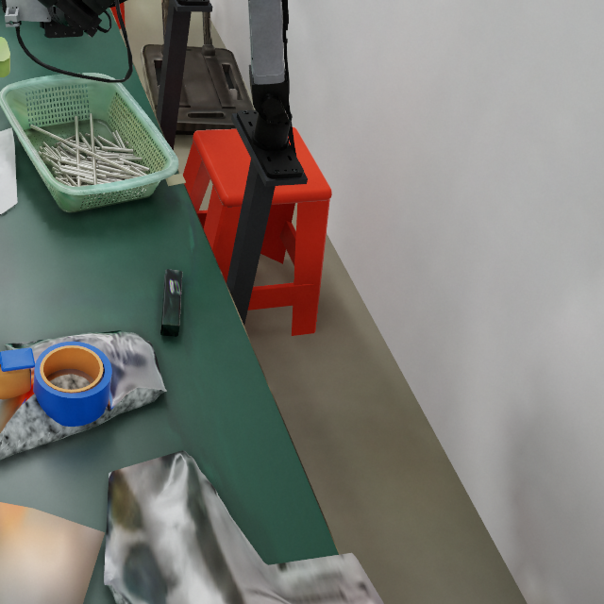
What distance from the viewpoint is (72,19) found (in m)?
1.594

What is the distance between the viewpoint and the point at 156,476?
1267 mm

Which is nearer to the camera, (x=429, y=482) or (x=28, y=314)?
(x=28, y=314)

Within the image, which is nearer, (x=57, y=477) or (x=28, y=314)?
(x=57, y=477)

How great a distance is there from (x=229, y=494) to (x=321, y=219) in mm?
1183

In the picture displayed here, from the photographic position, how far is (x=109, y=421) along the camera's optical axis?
131.8cm

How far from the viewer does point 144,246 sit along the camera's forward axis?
1582mm

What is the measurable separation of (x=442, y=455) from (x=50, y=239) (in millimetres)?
1190

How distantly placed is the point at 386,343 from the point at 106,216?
3.817 feet

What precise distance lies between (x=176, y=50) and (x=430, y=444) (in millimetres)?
1110

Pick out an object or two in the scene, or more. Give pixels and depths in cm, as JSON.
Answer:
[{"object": "green plastic basket", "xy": [14, 114], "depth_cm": 169.6}, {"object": "tape dispenser", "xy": [58, 410], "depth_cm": 124.8}]

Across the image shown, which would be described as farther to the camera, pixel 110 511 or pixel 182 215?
pixel 182 215

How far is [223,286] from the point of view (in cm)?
155.0

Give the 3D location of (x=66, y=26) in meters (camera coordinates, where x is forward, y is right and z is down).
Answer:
(1.701, -0.400, -0.468)

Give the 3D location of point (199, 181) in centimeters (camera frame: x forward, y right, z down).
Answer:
(244.4, -25.0, -29.4)

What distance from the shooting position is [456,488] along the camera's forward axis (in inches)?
91.04

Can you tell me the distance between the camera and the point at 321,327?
2.615 meters

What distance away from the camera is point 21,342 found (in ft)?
4.555
